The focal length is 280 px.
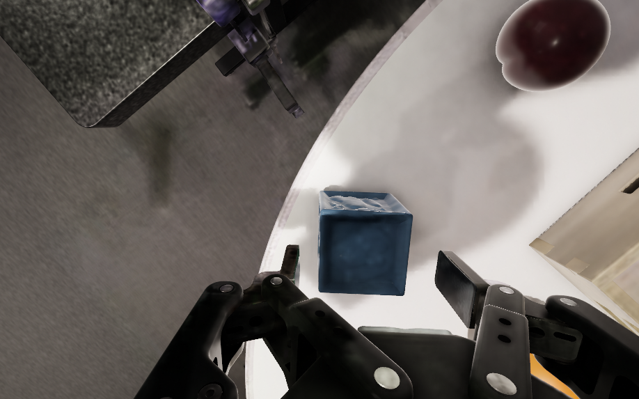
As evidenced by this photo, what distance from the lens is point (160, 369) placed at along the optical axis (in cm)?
6.9

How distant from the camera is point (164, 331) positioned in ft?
4.925

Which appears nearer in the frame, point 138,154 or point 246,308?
point 246,308

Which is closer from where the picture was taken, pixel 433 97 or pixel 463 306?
pixel 463 306

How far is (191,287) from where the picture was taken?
1433 mm

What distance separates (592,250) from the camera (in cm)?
19.1

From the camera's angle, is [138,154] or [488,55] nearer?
[488,55]

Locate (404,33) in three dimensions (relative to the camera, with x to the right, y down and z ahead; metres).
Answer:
(0.056, -0.111, 0.190)

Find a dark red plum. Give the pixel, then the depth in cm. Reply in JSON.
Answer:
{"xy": [534, 44], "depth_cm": 15.4}

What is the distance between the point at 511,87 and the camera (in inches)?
7.89

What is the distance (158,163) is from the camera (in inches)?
49.73

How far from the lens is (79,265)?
1.393 metres

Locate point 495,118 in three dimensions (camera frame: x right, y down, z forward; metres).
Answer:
(0.124, -0.058, 0.205)

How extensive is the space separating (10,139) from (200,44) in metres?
1.635

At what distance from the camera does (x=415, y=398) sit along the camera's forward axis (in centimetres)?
6.9

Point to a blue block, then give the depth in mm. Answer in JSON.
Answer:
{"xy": [370, 261], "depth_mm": 177}

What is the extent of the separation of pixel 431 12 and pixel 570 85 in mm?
109

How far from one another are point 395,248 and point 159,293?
1.614 m

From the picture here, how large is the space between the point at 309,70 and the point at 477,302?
1.206m
